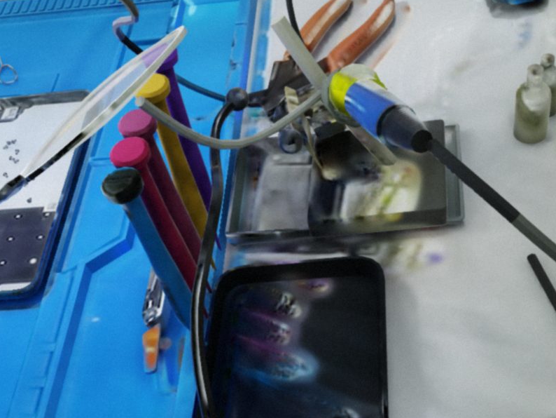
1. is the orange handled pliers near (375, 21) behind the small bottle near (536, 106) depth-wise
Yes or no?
yes
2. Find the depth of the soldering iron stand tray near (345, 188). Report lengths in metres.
0.419
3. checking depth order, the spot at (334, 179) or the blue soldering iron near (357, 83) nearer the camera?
blue soldering iron near (357, 83)
